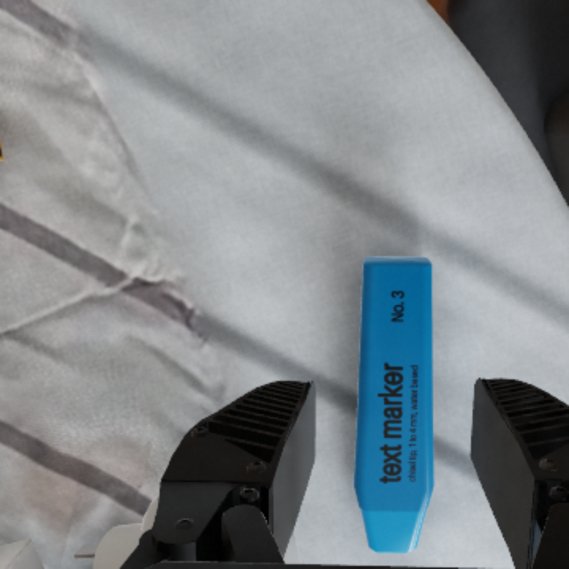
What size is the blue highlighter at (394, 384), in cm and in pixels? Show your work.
Real size ≈ 8.3 cm
Edge pixels: (394, 256), (394, 511)
Size in the image = 511 - 256 = 255 px
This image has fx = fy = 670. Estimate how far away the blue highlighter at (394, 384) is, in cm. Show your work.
Distance = focal length * real size / size in the image = 670 * 8.3 / 255 = 21.8 cm
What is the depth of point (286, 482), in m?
0.151
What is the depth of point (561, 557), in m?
0.107
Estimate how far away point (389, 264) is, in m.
0.197
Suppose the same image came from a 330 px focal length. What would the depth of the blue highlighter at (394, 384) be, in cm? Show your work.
Distance = focal length * real size / size in the image = 330 * 8.3 / 255 = 10.7 cm
